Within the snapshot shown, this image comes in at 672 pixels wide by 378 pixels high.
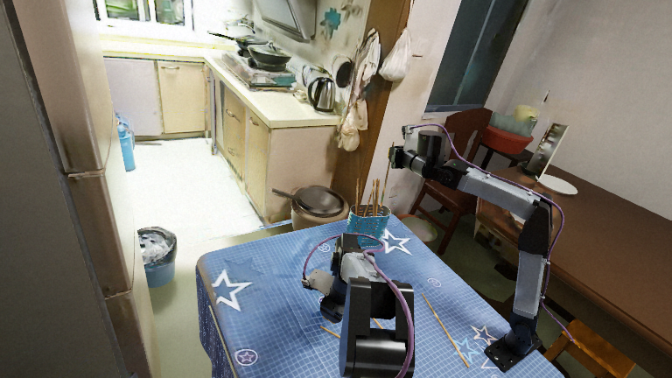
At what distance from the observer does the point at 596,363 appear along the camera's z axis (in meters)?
1.33

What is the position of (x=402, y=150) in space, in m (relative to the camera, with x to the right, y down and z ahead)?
(0.201, -0.114, 0.954)

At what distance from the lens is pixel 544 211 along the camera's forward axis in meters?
0.71

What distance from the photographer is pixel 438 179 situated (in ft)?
2.76

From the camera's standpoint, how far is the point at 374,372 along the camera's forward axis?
405mm

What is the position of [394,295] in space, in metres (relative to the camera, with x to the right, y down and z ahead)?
(0.085, 0.156, 0.466)

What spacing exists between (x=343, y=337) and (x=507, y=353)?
0.70 metres

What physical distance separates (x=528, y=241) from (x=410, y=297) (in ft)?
1.56

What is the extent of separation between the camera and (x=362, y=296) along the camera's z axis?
0.43m

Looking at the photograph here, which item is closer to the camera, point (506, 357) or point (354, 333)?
point (354, 333)

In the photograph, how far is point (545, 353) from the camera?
149.3cm

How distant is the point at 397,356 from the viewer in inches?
16.10

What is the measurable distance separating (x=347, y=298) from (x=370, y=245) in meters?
0.76

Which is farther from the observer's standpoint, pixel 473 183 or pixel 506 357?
pixel 506 357

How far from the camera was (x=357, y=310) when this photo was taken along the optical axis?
423 mm

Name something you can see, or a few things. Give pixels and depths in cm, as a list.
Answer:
- teal chopstick holder (365, 225): 113.0 cm

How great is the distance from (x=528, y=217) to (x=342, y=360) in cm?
58.0

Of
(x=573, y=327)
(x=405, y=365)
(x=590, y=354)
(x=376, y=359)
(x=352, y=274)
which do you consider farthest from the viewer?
(x=573, y=327)
